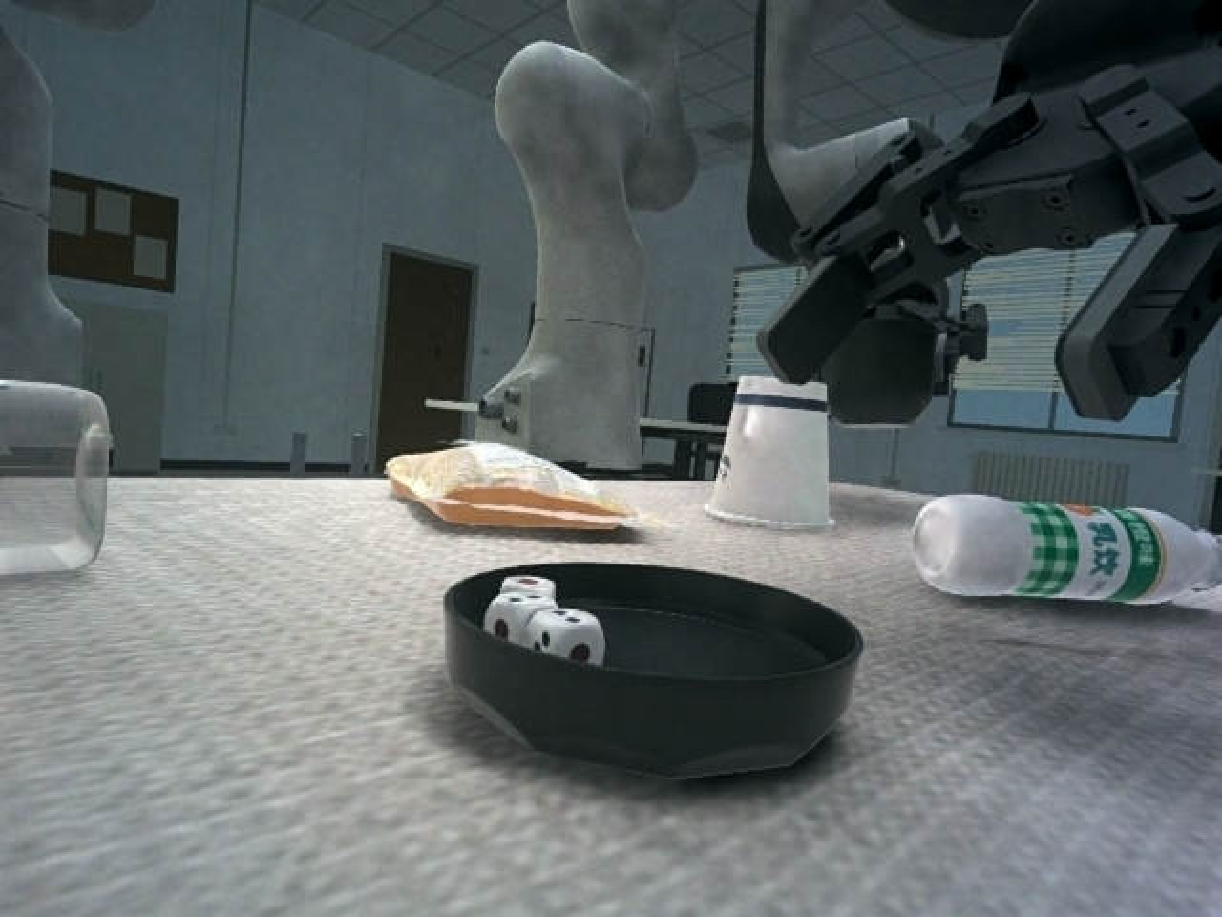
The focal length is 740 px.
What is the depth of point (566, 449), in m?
0.701
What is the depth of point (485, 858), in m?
0.090
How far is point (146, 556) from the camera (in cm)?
23.3
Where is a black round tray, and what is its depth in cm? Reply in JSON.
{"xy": [772, 692], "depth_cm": 11.3}
